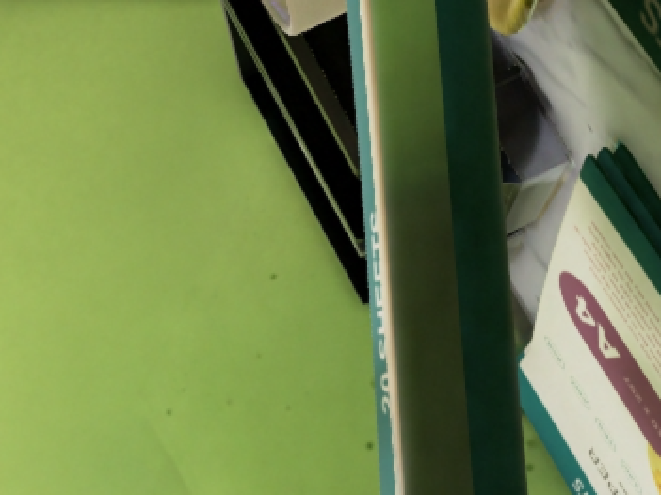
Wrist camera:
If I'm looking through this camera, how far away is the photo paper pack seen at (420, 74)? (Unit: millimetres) 61 millimetres
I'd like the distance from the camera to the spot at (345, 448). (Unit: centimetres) 77.3 centimetres
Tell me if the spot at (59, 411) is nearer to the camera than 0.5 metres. nope
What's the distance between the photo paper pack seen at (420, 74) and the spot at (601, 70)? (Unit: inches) 16.9 inches
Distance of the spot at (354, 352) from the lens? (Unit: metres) 0.794 metres
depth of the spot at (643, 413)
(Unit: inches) 22.4 inches
